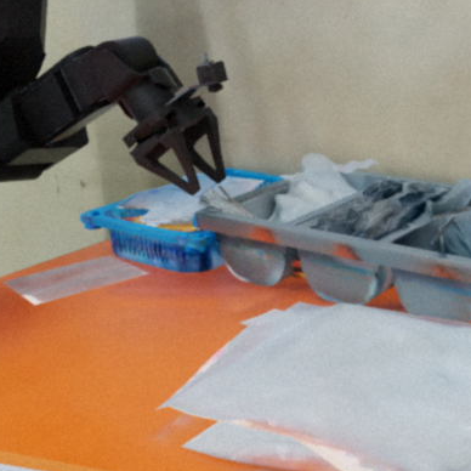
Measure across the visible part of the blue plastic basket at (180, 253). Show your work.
True size ~ 19.7 cm
Opposite edges: (81, 213), (221, 264)
Apparent size = sqrt((221 - 81)**2 + (264 - 213)**2) = 149 px
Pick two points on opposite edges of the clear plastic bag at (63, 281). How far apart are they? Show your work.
True size ~ 15.0 cm
Opposite edges: (17, 293), (132, 264)
Apparent size = sqrt((132 - 17)**2 + (293 - 264)**2) = 119 px
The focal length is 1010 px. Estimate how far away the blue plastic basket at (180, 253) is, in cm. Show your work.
Depth = focal length * true size / apparent size = 1010 * 19.7 / 149 = 133.5 cm
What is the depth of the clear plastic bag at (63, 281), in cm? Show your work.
Depth = focal length * true size / apparent size = 1010 * 15.0 / 119 = 127.3 cm
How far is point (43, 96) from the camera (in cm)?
127.3
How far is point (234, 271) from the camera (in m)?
1.213
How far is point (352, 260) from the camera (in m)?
1.105
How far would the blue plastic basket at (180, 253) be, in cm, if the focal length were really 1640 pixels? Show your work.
Depth = focal length * true size / apparent size = 1640 * 19.7 / 149 = 216.8 cm
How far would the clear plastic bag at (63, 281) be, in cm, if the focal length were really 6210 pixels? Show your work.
Depth = focal length * true size / apparent size = 6210 * 15.0 / 119 = 782.8 cm
